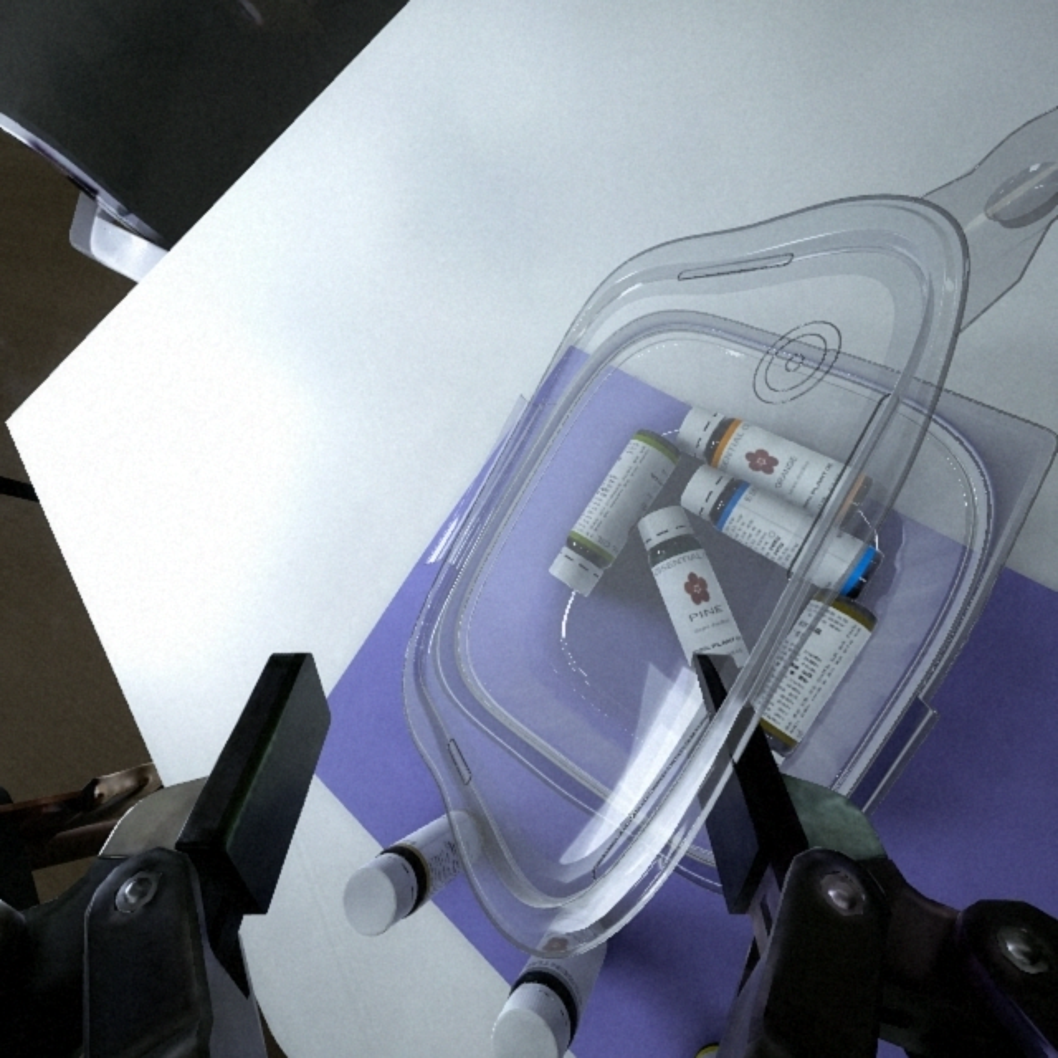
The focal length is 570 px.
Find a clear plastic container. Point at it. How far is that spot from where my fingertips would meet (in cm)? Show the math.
Where the fingertips would meet: pixel (505, 654), depth: about 12.3 cm
Clear plastic container: pixel (569, 761), depth: about 12.3 cm
Ahead = object depth - fingertip depth = 12.3 - 12.3 = 0.0 cm
Right of the fingertips: about 1.4 cm
Down from the fingertips: about 2.3 cm
Total distance = sqrt(ahead^2 + right^2 + down^2) = sqrt(0.0^2 + 1.4^2 + 2.3^2) = 2.7 cm
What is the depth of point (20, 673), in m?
1.407
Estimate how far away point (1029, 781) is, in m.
0.207
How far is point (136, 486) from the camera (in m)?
0.381
